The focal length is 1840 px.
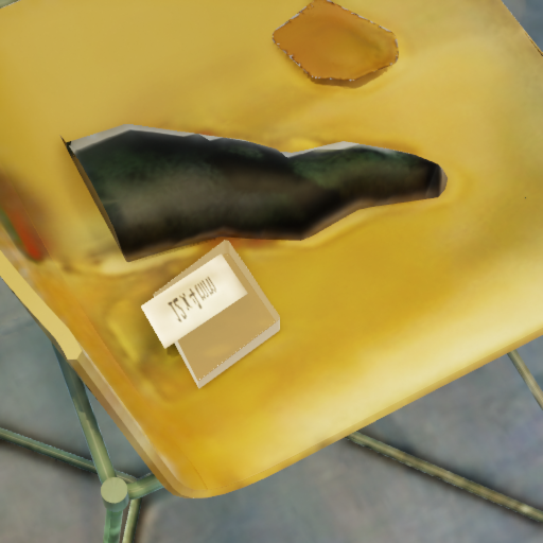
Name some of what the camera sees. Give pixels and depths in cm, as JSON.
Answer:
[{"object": "small box", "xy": [208, 300], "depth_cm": 125.3}]

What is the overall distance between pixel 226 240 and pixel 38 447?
2.426 feet

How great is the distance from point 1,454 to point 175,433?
2.700 feet

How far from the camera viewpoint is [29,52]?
1.36 m

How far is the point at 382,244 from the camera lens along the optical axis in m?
1.30

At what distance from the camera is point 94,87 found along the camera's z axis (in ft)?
4.45

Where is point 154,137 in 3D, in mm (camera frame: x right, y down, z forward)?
(-84, -96, 1316)

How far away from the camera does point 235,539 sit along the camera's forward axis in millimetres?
1955

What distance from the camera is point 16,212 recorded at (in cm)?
127.8

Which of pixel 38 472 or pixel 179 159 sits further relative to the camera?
pixel 38 472

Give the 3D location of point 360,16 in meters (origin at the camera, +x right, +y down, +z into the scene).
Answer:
(0.066, -0.191, 1.382)

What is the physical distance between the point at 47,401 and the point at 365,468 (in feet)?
1.16

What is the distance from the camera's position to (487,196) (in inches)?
51.71

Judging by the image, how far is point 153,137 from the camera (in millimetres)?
1316

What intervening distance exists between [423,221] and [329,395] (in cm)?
15.8

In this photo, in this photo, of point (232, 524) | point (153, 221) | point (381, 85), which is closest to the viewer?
point (153, 221)

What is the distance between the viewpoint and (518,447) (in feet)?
6.57

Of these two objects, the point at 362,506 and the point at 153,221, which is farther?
the point at 362,506
